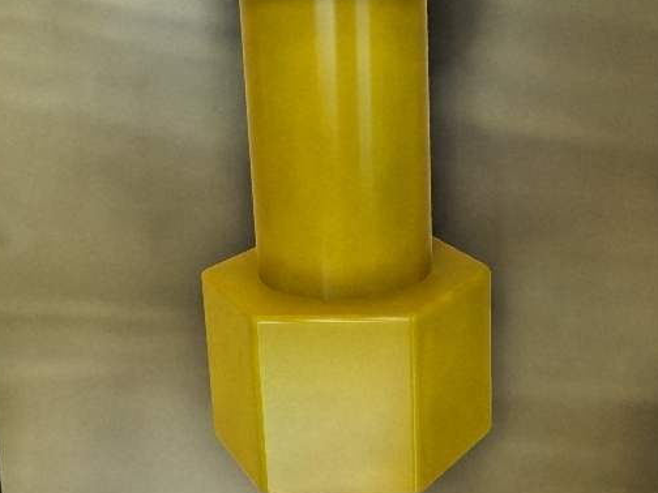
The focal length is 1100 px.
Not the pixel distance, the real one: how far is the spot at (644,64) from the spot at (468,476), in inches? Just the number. 2.0
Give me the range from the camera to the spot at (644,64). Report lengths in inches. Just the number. 4.4
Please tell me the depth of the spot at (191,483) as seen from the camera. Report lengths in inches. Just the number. 5.2
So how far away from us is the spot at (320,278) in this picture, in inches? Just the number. 3.9
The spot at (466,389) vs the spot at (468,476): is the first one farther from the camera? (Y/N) N.
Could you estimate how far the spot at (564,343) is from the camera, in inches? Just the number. 4.8
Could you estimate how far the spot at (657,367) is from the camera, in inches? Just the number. 4.8
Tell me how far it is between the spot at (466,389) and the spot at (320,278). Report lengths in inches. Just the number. 0.7
